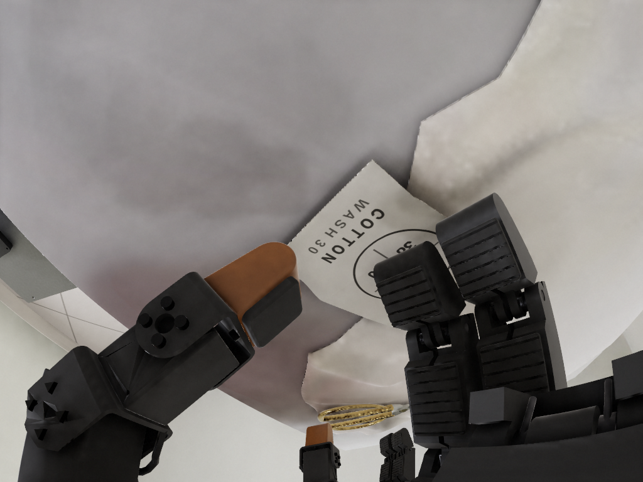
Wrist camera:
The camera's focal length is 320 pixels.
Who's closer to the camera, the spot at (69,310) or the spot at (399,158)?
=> spot at (399,158)
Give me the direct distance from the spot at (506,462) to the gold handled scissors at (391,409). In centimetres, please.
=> 37.0
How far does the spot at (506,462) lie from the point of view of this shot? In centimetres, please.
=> 2.2
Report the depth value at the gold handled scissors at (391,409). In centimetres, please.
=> 34.0
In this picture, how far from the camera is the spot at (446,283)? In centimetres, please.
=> 10.7
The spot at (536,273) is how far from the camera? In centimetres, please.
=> 9.1
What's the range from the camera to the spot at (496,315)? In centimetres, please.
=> 9.6
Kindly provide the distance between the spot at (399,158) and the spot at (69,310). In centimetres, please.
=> 192.8
